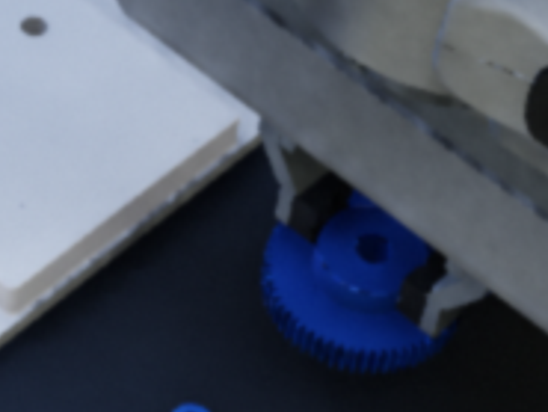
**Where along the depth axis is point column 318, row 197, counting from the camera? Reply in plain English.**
Roughly 54 cm from the viewpoint.

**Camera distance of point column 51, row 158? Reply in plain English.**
It's 59 cm away.

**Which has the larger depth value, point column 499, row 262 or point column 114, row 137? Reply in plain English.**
Point column 114, row 137 is deeper.

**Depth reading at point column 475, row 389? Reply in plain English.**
Approximately 58 cm.

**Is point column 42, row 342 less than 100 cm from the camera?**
yep

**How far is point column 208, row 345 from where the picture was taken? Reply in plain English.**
58 cm.

